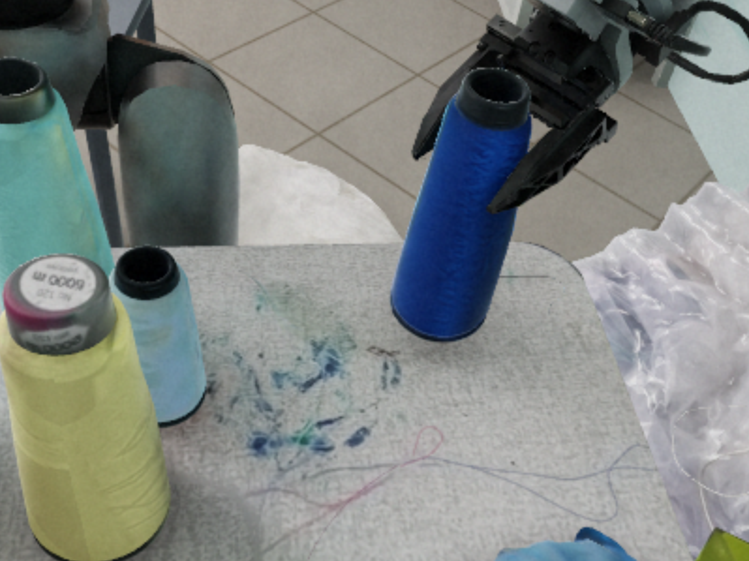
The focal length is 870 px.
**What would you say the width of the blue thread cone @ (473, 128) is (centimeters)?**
5.6 centimeters

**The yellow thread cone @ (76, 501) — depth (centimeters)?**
38.6 centimeters

